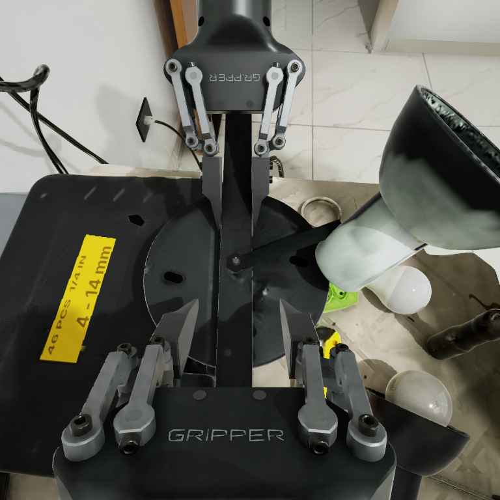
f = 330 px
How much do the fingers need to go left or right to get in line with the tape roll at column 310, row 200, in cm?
Maybe 9.5 centimeters right.

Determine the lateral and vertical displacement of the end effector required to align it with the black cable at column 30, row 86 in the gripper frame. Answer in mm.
Move 233 millimeters left and 153 millimeters up.

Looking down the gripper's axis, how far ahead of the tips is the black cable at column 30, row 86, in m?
Estimated 0.212 meters.

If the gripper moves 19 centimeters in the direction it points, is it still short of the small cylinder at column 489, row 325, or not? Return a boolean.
False

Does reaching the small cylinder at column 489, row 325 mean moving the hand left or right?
Easy: right.

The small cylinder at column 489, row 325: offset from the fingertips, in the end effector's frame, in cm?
Move the gripper 22.2 centimeters right, 6.3 centimeters down and 7.7 centimeters forward.

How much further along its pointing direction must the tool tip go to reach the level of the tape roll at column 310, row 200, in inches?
11.6 inches more.

